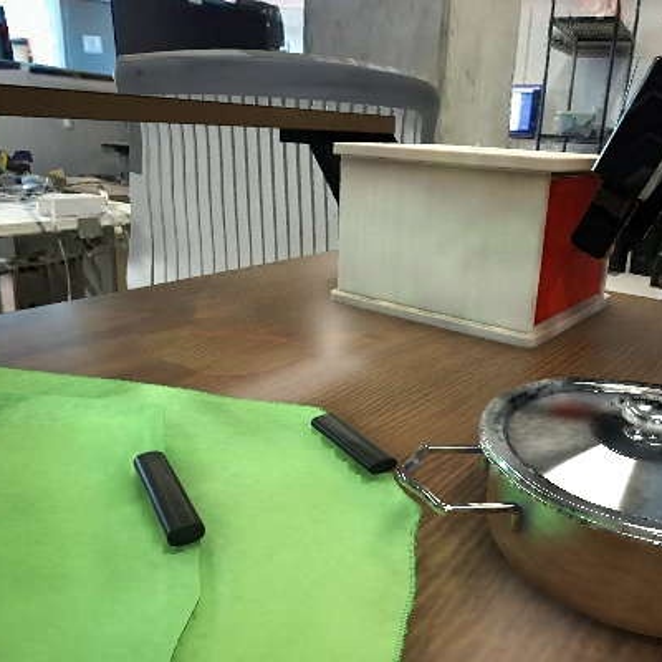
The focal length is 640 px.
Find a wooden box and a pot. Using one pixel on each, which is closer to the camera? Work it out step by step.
Wooden box: at (442, 224), depth ≈ 39.0 cm
Pot: at (565, 553), depth ≈ 16.1 cm
Compare the depths: 16.1 < 39.0
Answer: pot
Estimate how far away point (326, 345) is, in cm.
36.0
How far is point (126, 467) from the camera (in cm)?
21.3
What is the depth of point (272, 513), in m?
0.199
